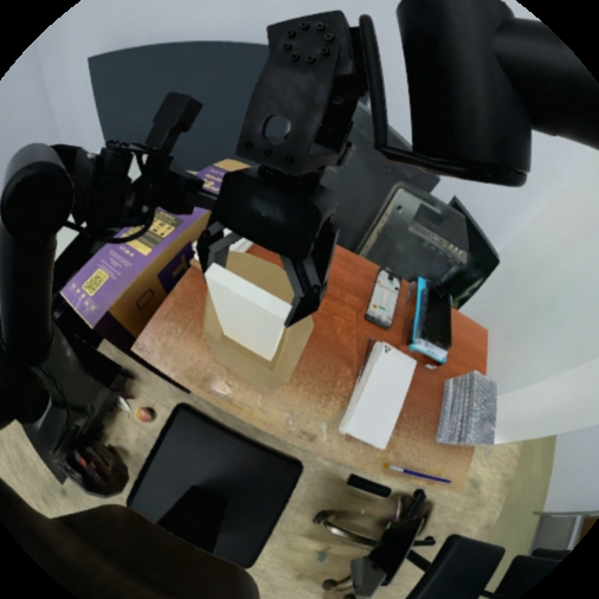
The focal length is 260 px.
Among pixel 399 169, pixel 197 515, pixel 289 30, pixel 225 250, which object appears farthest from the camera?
pixel 197 515

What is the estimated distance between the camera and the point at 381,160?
430mm

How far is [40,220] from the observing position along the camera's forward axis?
13.2cm

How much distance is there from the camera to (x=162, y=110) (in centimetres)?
21.8

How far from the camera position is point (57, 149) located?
0.16 m

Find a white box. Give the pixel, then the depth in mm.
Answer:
[239,317], 270 mm

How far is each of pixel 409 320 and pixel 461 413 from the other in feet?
0.78

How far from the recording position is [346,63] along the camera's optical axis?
0.09m

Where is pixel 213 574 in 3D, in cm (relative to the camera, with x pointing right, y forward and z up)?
(-6.7, 10.8, -21.7)

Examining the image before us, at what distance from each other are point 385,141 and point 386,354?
409mm

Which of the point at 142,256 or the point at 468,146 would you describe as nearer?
the point at 468,146

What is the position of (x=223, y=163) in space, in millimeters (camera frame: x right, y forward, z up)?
(-220, 645, 392)

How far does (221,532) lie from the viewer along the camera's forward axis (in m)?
0.65

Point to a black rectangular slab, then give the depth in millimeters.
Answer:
(440, 320), 505 millimeters

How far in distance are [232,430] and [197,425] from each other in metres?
0.14

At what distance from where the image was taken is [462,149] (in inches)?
3.64

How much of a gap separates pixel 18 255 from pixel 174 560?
0.29 meters

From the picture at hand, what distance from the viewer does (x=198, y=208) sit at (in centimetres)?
53.4

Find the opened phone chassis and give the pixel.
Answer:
(382,297)

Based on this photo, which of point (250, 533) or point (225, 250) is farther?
point (250, 533)
